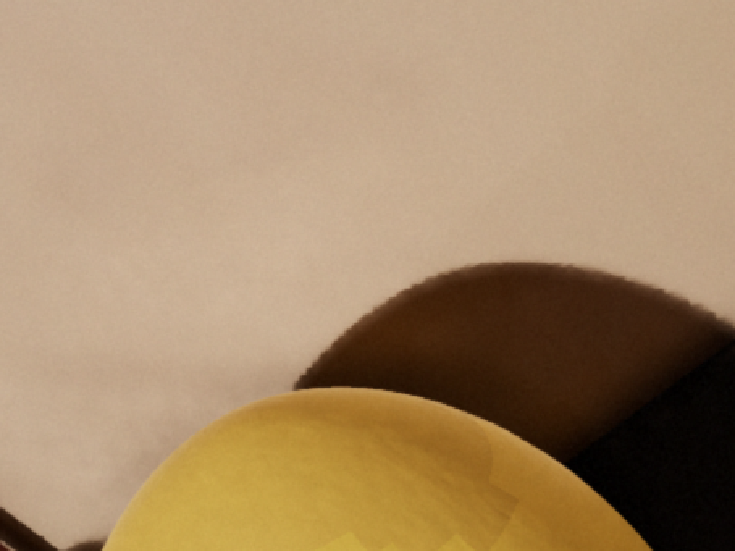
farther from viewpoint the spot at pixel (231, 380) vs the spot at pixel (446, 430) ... spot at pixel (231, 380)
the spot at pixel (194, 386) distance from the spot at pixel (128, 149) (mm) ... 26
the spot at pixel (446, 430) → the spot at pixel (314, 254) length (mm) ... 31
